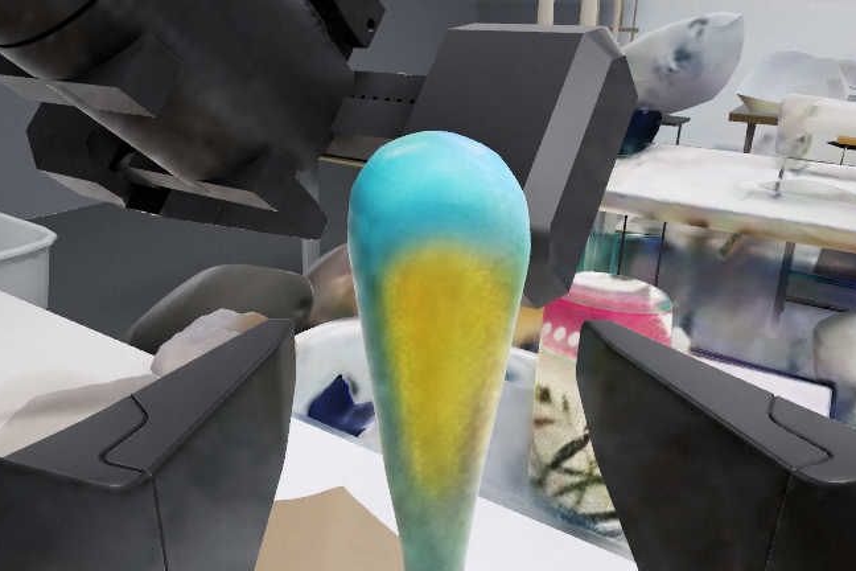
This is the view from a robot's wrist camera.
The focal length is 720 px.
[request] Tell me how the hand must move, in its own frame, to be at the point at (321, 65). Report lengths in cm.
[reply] left by 2.4, up by 3.5 and forward by 8.1
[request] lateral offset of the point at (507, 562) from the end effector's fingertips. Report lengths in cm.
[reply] right by 7.1
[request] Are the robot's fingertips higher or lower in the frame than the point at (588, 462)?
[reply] higher
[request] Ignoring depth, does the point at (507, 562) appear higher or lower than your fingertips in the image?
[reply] lower
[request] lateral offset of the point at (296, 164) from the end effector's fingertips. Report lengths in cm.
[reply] left by 3.1
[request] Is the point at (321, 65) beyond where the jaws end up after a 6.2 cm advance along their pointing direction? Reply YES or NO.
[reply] YES
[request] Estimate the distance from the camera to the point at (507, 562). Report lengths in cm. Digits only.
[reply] 51.4
